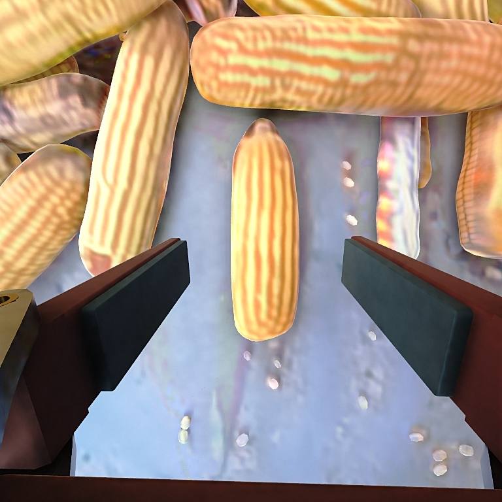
For a straight-on approach to the ear near (112, 210), what lateral and vertical repositioning does the gripper need first? Reply in plain English.

You point straight at the ear near (112, 210) after moving 94 millimetres left and 16 millimetres up.

Tell me if the tool tip is pointed at the long ear near (268, 66) with no more than 42 millimetres of miss.

No.

does the short orange ear near (268, 184) fall within 100 millimetres of gripper tips

Yes.

Does the point at (113, 192) lie closer than 61 millimetres to the tips of the claw?

No.

Determine the left-right offset of the point at (235, 168) from the fingertips. Reply in plain English.

With respect to the gripper tips, the lateral displacement of the point at (235, 168) is 19 millimetres left.

How far apart are the jaw tips and the point at (287, 7)? Reply in plain English.

The separation between the fingertips and the point at (287, 7) measures 193 millimetres.

Would the ear near (112, 210) remain out ahead of the end effector after it moves 20 millimetres forward?

Yes.

